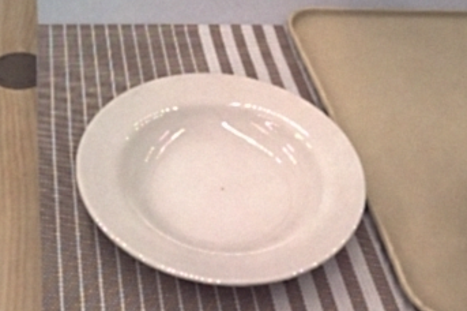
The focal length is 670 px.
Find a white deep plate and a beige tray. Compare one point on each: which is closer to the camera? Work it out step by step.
White deep plate: at (283, 169), depth ≈ 53.7 cm
Beige tray: at (466, 150), depth ≈ 60.5 cm
Comparison: 53.7 < 60.5
Answer: white deep plate
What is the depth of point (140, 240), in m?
0.44
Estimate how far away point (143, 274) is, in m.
0.46
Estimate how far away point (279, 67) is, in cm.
64.3
